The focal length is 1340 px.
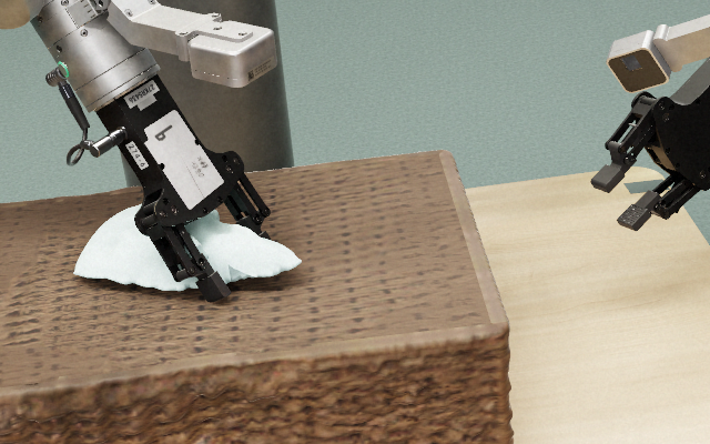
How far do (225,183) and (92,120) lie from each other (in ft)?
6.52

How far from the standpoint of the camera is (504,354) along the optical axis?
0.87 m

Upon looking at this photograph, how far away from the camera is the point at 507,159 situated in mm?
2558

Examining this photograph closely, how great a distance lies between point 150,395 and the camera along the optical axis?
856 mm

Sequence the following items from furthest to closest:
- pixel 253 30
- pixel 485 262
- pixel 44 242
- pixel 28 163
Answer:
pixel 28 163
pixel 44 242
pixel 485 262
pixel 253 30

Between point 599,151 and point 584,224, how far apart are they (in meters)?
1.39

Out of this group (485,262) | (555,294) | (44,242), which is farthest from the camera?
(555,294)

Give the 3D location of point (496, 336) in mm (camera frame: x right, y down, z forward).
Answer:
(91, 74, 860)

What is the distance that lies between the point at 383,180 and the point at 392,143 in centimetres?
161.2

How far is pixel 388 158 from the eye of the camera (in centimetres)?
107.3

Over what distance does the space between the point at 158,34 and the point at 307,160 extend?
1.78m

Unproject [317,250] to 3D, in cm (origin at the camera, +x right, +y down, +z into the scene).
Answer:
(-2.7, 2.0, 96.2)

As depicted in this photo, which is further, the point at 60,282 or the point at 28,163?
the point at 28,163

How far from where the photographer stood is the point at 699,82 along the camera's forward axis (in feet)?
3.27

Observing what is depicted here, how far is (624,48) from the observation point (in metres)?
1.10

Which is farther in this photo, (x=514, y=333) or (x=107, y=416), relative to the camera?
(x=514, y=333)

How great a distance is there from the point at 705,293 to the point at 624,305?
68 millimetres

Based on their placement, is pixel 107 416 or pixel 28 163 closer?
pixel 107 416

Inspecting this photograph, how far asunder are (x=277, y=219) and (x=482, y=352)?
21.6 centimetres

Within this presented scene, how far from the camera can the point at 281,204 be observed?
1.02m

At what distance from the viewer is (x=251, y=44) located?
811 mm

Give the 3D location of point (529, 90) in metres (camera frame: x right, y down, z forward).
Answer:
(0.366, -0.275, 2.803)

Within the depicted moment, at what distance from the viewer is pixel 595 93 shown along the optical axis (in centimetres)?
276.6
